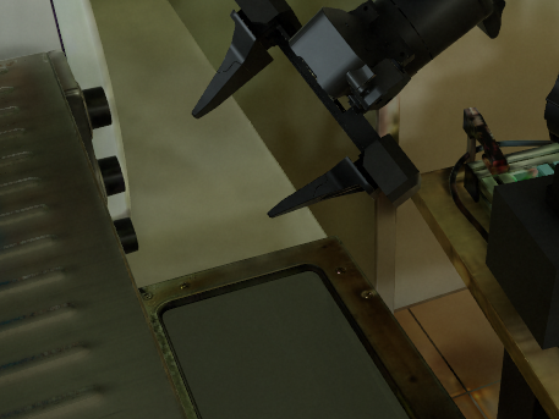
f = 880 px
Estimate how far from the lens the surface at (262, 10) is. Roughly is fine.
0.60 m
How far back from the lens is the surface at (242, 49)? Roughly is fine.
0.61 m
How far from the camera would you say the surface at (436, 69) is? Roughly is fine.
1.71 m
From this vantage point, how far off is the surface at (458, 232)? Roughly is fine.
1.09 m
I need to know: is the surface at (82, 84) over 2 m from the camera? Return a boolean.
False
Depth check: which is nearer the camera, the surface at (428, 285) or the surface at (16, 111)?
The surface at (16, 111)
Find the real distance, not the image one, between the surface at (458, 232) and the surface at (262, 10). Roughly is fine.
0.57 m
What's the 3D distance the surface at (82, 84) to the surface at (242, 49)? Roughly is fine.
0.21 m
